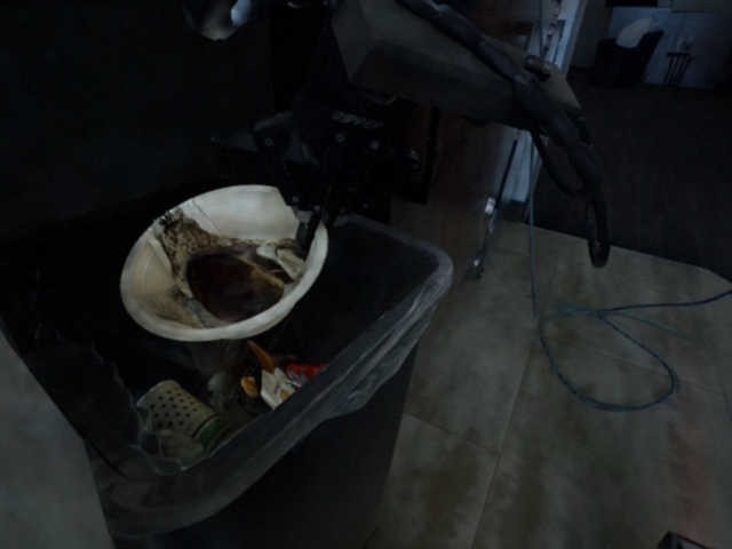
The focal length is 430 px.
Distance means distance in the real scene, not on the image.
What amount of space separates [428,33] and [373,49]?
3.7cm

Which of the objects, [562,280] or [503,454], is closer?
[503,454]

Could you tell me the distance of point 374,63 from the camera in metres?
0.168

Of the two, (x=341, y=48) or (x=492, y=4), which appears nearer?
(x=341, y=48)

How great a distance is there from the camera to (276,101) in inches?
46.81

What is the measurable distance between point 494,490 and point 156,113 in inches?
39.94

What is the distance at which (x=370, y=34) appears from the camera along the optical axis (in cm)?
16.0

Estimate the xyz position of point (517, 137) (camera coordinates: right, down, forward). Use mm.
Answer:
(438, -395, 1247)

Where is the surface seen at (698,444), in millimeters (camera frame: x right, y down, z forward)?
(741, 379, 962)

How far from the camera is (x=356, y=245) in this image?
556mm

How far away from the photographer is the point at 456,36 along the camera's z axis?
0.190 m

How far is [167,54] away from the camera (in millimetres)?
867

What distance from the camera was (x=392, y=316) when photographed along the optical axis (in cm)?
39.8

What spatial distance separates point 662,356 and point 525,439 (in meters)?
0.562

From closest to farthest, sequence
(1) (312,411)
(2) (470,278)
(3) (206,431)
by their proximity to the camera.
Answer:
(1) (312,411), (3) (206,431), (2) (470,278)

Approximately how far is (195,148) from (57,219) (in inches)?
13.22

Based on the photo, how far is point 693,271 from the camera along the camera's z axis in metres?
1.622
